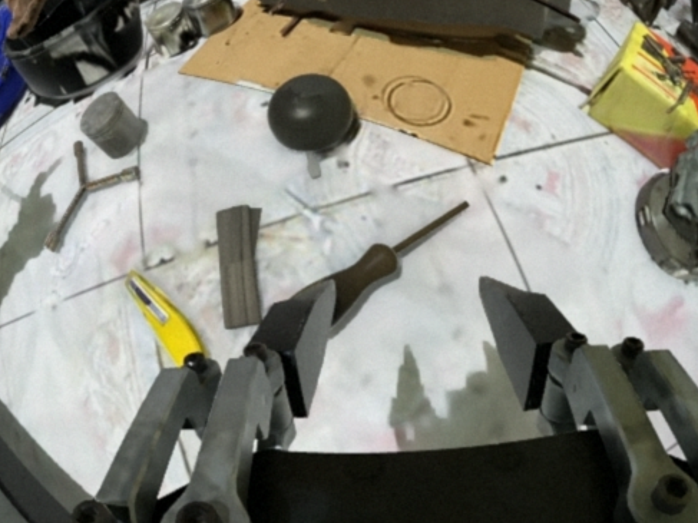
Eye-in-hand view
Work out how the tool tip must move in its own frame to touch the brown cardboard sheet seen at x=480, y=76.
Right by 87 millimetres, up by 121 millimetres and forward by 263 millimetres

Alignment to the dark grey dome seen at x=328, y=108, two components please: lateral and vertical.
Left by 58 millimetres and up by 78 millimetres

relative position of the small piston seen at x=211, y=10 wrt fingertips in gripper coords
Left by 222 millimetres, up by 225 millimetres and forward by 297 millimetres

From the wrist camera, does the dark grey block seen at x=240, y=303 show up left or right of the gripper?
Left

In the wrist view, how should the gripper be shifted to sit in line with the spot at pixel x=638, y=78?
Right by 226 millimetres and up by 130 millimetres

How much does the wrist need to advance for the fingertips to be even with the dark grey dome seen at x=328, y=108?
Around 192 millimetres

